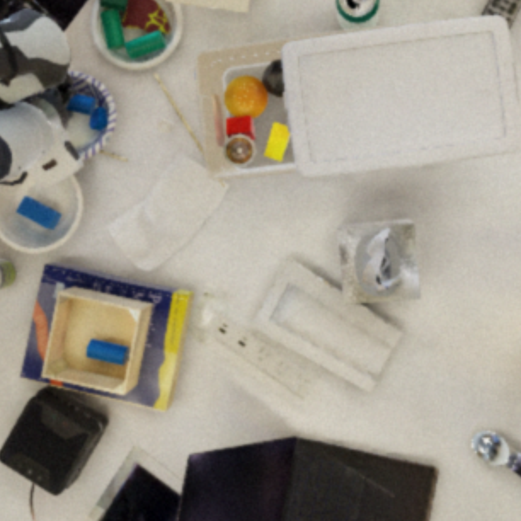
the white bin lid @ (329,79) how wide
=> 0.20 m
The white bin lid @ (329,79) — depth?
=> 1.16 m
Give me the longest visible dimension of the white bin lid @ (329,79).
=> 0.34 m
